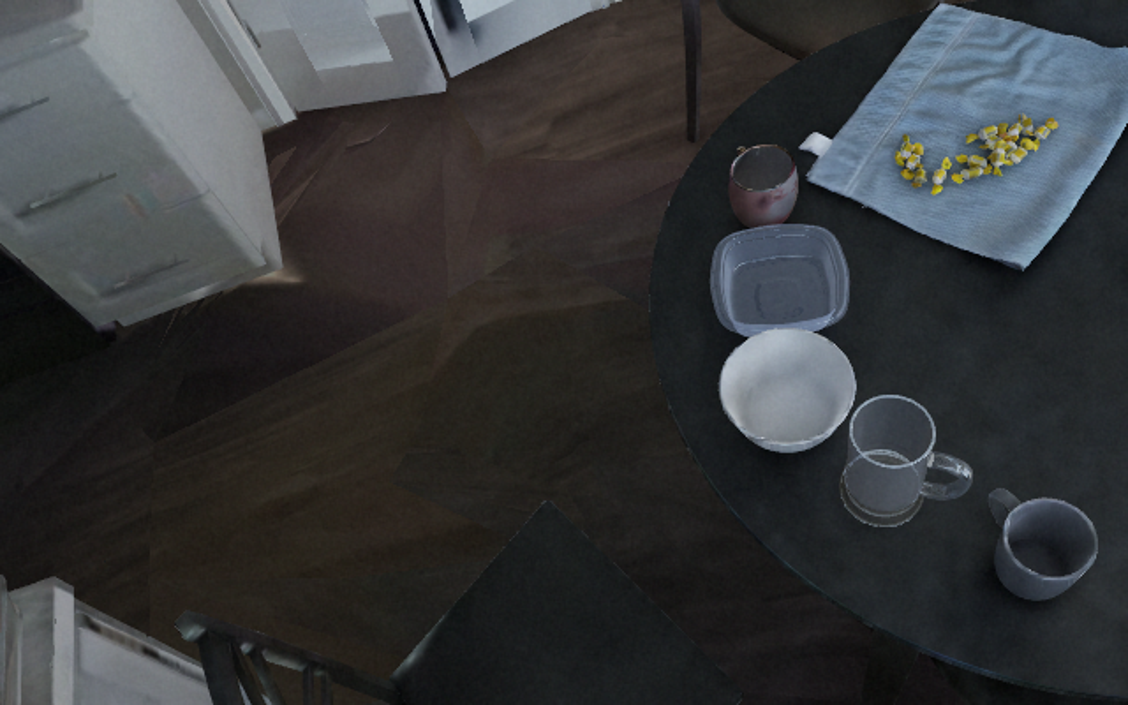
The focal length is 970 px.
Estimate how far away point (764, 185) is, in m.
1.40
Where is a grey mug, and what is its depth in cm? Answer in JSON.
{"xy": [1067, 538], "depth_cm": 104.1}
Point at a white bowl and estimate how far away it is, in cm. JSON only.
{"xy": [785, 367], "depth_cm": 124.5}
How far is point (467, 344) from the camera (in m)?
2.31
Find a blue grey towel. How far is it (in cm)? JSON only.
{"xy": [1014, 212], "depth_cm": 130.9}
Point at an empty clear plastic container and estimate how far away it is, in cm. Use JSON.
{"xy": [785, 258], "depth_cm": 134.8}
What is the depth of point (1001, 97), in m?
1.41
